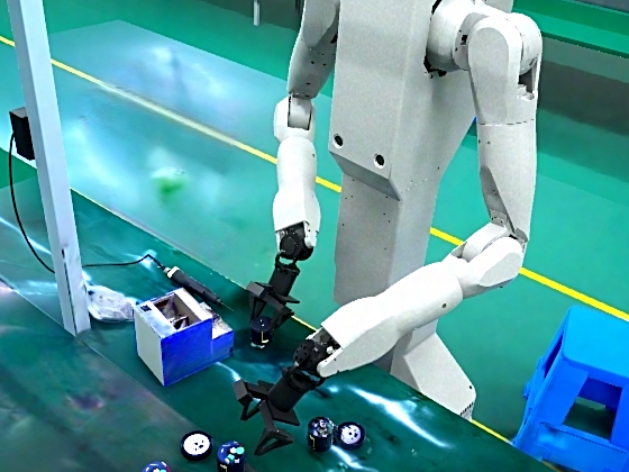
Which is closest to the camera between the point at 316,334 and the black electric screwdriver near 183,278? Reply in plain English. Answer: Between the point at 316,334 and the black electric screwdriver near 183,278, the one that comes first in depth is the point at 316,334.
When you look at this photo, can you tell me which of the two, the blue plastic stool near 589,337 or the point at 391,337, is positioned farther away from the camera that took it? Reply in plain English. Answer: Comparing the blue plastic stool near 589,337 with the point at 391,337, the object at greater depth is the blue plastic stool near 589,337.
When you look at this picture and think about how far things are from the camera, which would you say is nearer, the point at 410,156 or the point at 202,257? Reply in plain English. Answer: For the point at 410,156 versus the point at 202,257, closer to the camera is the point at 410,156.
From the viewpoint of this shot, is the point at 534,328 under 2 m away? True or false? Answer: False
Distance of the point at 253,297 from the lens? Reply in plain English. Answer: The estimated depth of the point at 253,297 from the camera is 1.63 m.
